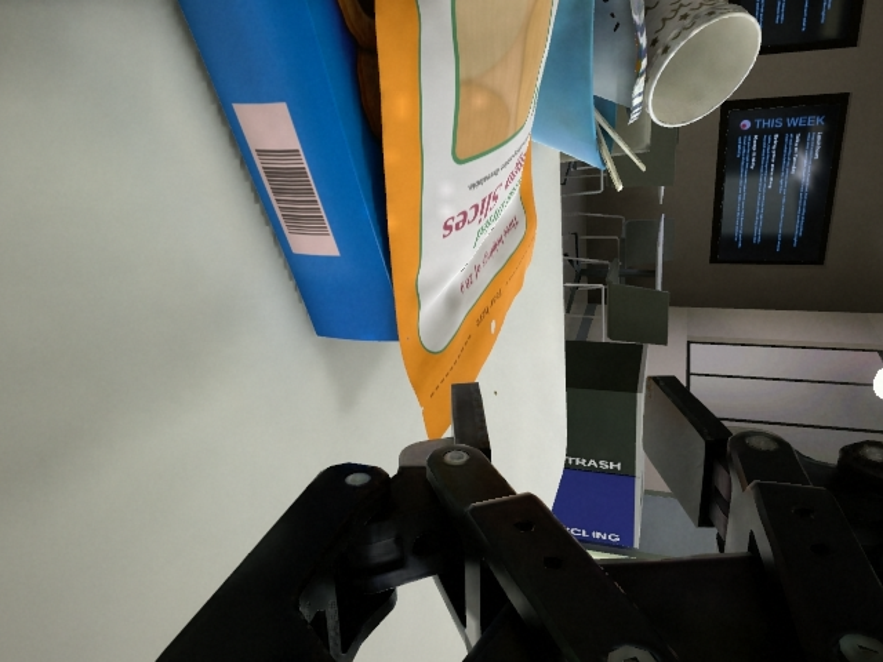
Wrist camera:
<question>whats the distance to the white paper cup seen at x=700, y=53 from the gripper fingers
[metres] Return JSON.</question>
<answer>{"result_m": 0.441}</answer>
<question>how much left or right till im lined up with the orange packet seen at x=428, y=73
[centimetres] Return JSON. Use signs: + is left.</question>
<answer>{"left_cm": 3.4}</answer>
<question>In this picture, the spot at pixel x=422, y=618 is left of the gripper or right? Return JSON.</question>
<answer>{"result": "left"}</answer>
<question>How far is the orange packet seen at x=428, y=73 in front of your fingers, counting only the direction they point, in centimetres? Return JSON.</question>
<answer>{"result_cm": 4.7}</answer>
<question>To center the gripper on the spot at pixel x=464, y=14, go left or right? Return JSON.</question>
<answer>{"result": "left"}</answer>
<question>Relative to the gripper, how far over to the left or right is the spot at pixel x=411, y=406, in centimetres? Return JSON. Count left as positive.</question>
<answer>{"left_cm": 4.3}</answer>
